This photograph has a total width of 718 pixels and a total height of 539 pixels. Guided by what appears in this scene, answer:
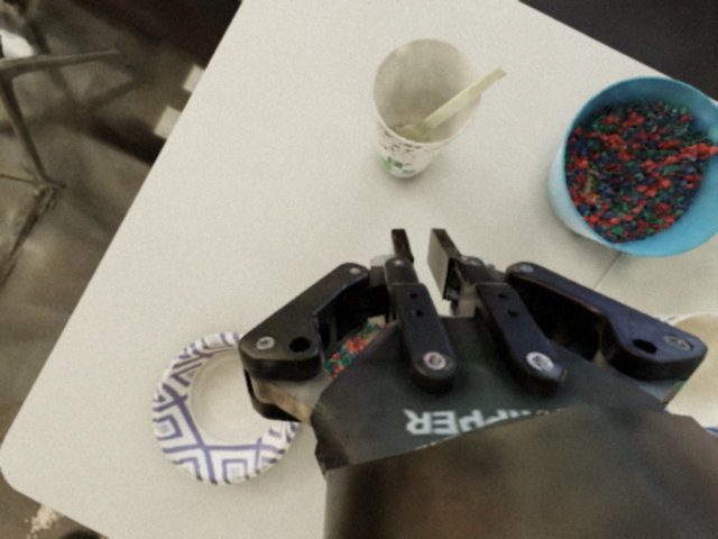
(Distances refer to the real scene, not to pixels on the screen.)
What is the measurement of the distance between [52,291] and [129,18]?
38.39 inches

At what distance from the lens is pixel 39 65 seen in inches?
39.40

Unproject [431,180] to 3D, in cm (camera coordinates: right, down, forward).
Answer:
(8.4, -10.4, 35.5)

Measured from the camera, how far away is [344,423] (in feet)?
0.218

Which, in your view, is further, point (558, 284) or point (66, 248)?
point (66, 248)

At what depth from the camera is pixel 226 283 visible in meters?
0.348

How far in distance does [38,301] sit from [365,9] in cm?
143.7

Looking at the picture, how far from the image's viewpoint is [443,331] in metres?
0.083

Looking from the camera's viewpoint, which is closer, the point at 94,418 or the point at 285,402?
the point at 285,402

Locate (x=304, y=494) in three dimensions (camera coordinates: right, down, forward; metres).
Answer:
(-0.061, 0.251, 0.341)

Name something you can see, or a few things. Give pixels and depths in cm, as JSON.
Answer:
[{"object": "blue bowl", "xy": [698, 217], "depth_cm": 30.8}]

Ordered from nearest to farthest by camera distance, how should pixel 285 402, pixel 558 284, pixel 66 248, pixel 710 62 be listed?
pixel 285 402 < pixel 558 284 < pixel 710 62 < pixel 66 248

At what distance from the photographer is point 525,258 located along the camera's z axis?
0.353m

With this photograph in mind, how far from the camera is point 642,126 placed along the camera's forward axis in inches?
12.36

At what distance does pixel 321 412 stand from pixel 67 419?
1.431 ft

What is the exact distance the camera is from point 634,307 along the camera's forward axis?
0.350 m

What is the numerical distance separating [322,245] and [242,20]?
28.1cm

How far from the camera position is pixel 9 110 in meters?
0.986
